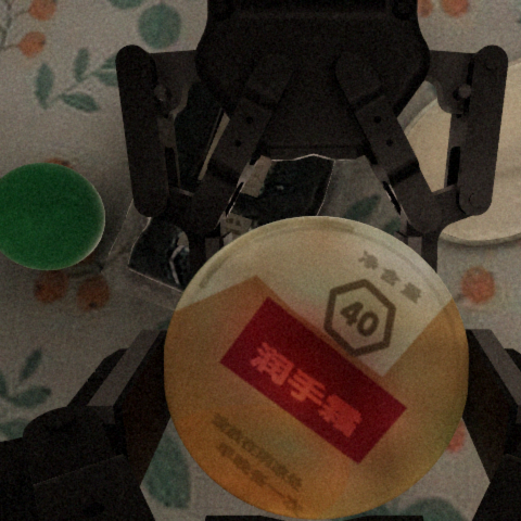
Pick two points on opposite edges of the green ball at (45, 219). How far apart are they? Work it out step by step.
Real size: about 6.0 cm
Opposite edges: (45, 162), (45, 270)
Apparent size = 270 - 162 = 108 px
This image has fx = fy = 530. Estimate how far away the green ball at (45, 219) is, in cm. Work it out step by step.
Distance from the camera = focal length * real size / apparent size = 530 * 6.0 / 108 = 29.4 cm
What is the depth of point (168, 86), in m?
0.19
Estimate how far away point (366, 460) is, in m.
0.13
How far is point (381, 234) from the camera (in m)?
0.13
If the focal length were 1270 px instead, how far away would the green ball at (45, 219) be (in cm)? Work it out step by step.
Distance from the camera = focal length * real size / apparent size = 1270 * 6.0 / 108 = 70.6 cm
